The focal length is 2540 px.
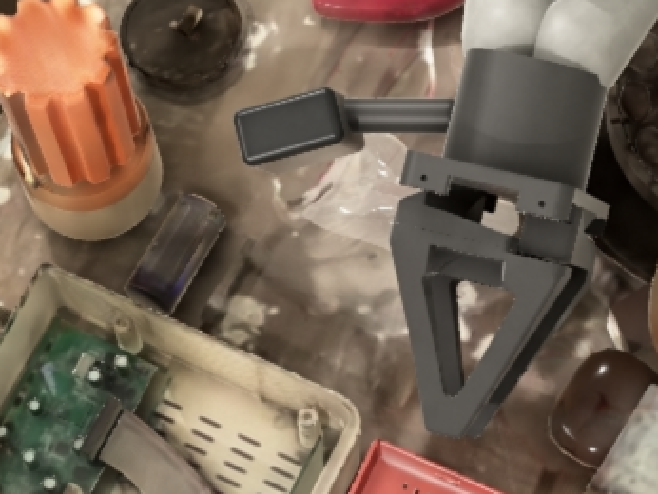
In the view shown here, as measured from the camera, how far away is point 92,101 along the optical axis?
0.988 m

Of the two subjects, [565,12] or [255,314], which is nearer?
[565,12]

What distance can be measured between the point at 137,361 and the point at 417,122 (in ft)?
0.528

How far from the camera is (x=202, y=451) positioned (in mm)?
1040

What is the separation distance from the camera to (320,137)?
97.5 centimetres

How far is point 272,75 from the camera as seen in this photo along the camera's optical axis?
3.646ft

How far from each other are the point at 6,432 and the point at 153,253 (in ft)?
0.316

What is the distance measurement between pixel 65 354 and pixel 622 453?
234mm

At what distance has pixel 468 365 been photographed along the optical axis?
3.453 ft

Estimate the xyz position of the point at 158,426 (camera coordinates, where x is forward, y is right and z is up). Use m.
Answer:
(1.045, -0.070, -0.074)

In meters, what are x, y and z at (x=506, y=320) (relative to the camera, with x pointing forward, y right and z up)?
(0.943, 0.066, -0.027)

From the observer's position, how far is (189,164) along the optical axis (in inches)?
43.17

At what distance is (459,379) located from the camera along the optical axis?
0.994 meters

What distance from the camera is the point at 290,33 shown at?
3.672 feet

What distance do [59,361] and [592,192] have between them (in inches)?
9.15
